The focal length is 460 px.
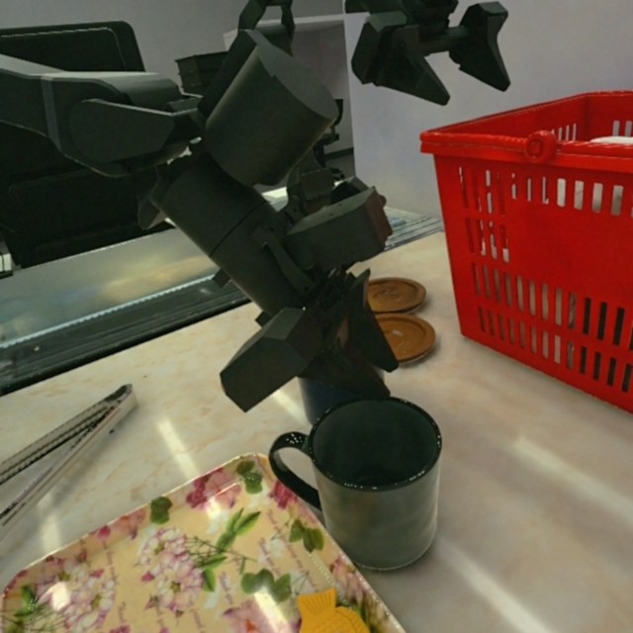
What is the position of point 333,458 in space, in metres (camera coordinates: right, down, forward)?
(0.014, 0.112, 0.361)

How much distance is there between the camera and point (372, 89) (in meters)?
1.048

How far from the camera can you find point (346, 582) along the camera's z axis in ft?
1.013

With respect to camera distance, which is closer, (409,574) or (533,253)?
(409,574)

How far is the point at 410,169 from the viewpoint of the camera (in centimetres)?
103.1

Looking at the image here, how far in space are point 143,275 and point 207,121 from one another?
684 mm

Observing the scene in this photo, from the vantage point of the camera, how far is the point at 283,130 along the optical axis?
25.0 centimetres

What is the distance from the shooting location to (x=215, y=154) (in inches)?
10.48

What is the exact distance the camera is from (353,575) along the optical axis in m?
0.306

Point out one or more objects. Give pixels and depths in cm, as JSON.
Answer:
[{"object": "red basket", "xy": [593, 245], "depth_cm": 37.7}, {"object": "dark green mug", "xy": [397, 496], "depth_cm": 28.1}]

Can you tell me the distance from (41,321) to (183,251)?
327mm

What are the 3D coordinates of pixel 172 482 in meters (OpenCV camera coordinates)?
(-0.132, 0.151, 0.421)

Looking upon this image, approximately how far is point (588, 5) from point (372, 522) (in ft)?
2.408

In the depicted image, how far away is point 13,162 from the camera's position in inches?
50.51

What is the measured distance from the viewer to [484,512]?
1.159 feet

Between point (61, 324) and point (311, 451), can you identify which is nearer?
point (311, 451)

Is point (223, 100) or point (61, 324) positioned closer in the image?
point (223, 100)

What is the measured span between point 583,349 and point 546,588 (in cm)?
22.7
